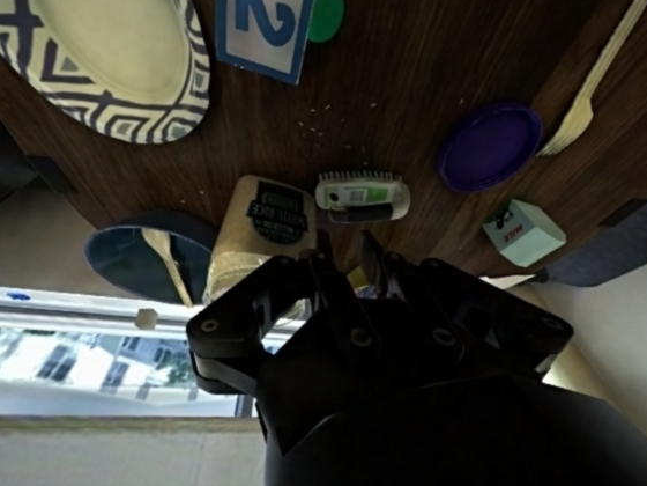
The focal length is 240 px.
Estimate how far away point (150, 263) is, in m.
0.38
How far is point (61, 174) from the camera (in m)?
0.28
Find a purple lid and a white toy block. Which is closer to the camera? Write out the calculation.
Purple lid: pixel (484, 148), depth ≈ 26.6 cm
White toy block: pixel (246, 17), depth ≈ 7.7 cm
Comparison: 7.7 < 26.6
Closer: white toy block
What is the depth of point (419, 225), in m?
0.36
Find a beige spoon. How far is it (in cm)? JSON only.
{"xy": [160, 247], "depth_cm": 33.9}
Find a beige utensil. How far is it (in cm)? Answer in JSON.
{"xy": [564, 138], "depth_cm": 24.8}
